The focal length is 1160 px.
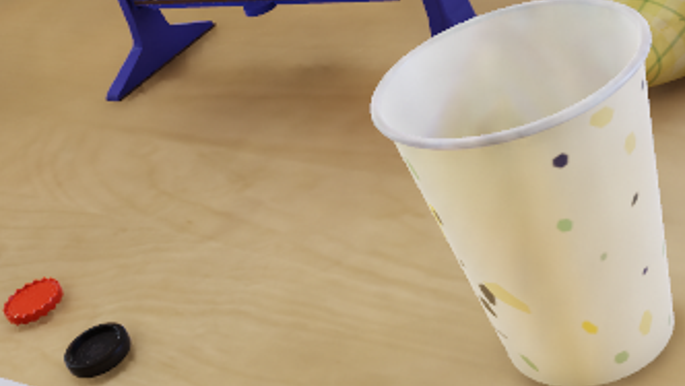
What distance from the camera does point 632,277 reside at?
382 millimetres

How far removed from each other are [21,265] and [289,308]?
7.74 inches

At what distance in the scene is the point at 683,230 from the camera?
1.511 ft

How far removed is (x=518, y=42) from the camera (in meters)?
0.414

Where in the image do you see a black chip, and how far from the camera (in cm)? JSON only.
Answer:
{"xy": [85, 349], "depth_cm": 52.3}

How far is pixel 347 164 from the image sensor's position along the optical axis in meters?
0.595

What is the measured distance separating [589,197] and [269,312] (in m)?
0.190

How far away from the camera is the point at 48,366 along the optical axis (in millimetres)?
531

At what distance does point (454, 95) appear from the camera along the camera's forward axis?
41.8 cm

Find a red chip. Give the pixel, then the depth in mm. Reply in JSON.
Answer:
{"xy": [44, 300], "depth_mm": 574}

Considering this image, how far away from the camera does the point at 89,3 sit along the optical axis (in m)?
0.993

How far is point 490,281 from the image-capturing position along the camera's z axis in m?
0.388

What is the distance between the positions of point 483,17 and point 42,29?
2.126 ft

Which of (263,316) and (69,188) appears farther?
(69,188)

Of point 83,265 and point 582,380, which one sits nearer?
point 582,380

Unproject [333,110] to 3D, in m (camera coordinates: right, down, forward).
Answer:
(-0.005, -0.046, 0.653)

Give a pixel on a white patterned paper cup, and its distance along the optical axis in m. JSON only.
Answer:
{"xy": [545, 182], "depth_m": 0.352}

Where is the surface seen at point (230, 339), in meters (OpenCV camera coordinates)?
(-0.049, 0.064, 0.500)

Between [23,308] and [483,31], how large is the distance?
0.948 feet

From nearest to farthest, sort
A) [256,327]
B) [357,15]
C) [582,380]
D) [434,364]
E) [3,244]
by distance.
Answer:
1. [582,380]
2. [434,364]
3. [256,327]
4. [3,244]
5. [357,15]
